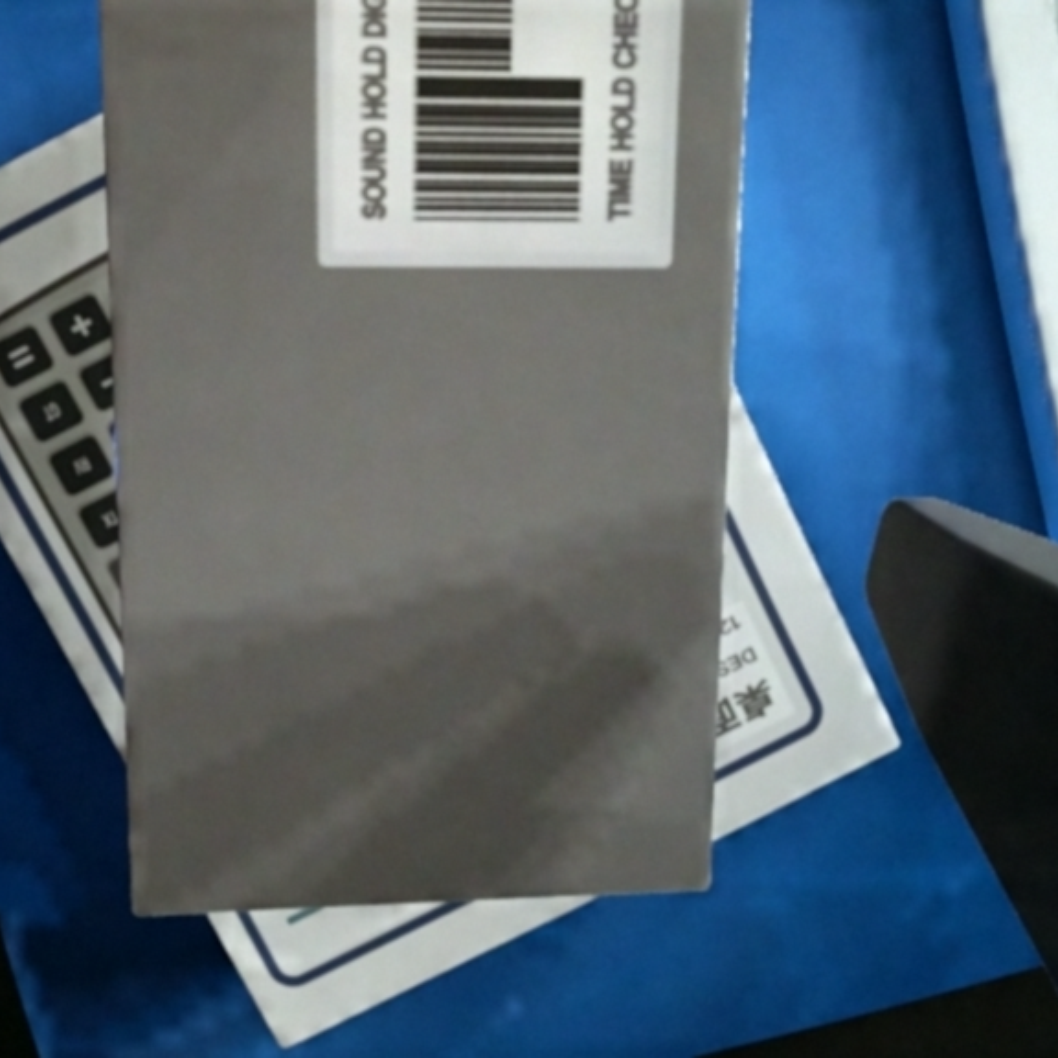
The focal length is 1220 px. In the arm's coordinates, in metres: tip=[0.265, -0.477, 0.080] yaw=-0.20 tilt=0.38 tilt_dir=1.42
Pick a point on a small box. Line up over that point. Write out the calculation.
Small box: at (414, 243)
Spot straight below the gripper: (404, 539)
Error right in the image ≈ 0.001 m
Error up in the image ≈ 0.029 m
Image right, in the arm's axes = (cos(yaw), sin(yaw)) = (cos(-0.20), sin(-0.20)) = (0.980, -0.199)
Image up, in the arm's axes = (-sin(yaw), cos(yaw)) = (0.199, 0.980)
Move = error right × image right + error up × image up = 0.001 × (0.980, -0.199) + 0.029 × (0.199, 0.980) = (0.007, 0.028) m
New position = tip + move = (0.265, -0.477) + (0.007, 0.028) = (0.272, -0.449) m
Distance to move = √(0.007² + 0.028²) = 0.029 m
Lined up to begin with (within 0.02 m)? 0.029 ≥ 0.02, so no
